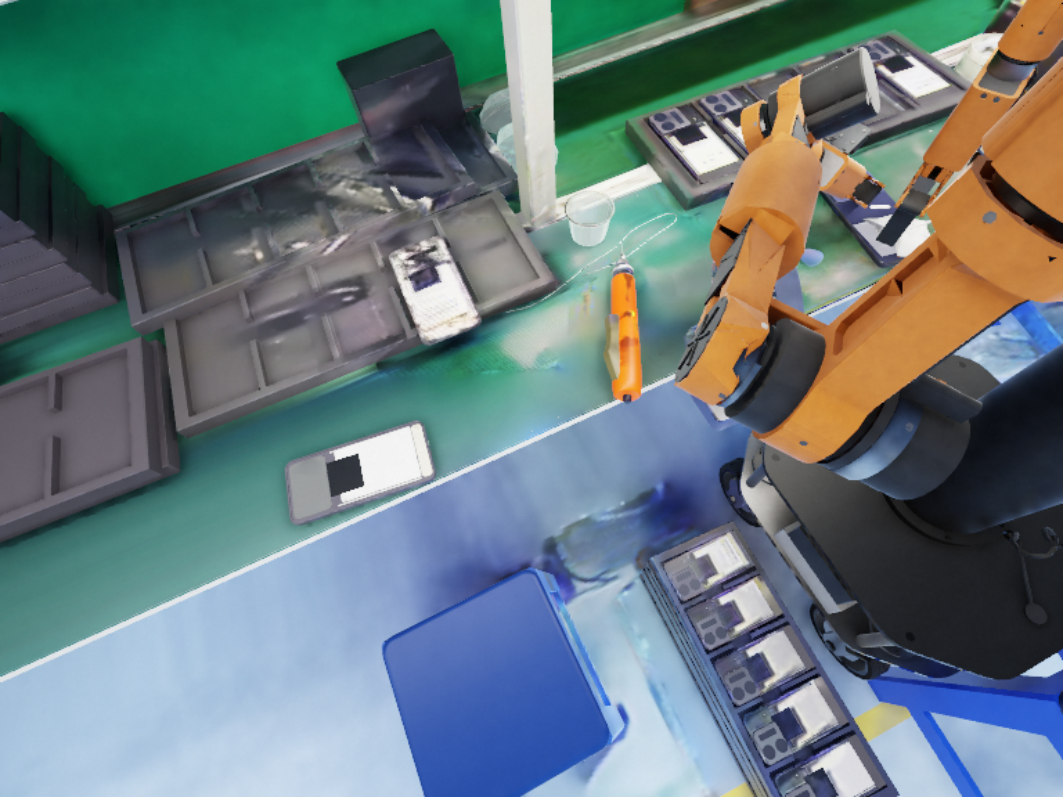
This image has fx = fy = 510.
Query: Which lies at a shorter distance from the camera: the blue plastic stool located at (498, 691) or the phone located at (793, 710)? Tell me briefly.
Result: Should be the blue plastic stool.
Query: Tell me how long the phone located at (793, 710) is, end to end. (in cm) Tell me briefly.
Result: 16.6 cm, roughly.
Query: distance the blue plastic stool located at (498, 691) and the orange screwdriver located at (630, 386)
(in cm) Tell me briefly.
Result: ~49.2 cm
Query: How far back from the lens is the tray located at (334, 201) (cm)? Tell me briefly.
Result: Maybe 75.2 cm.
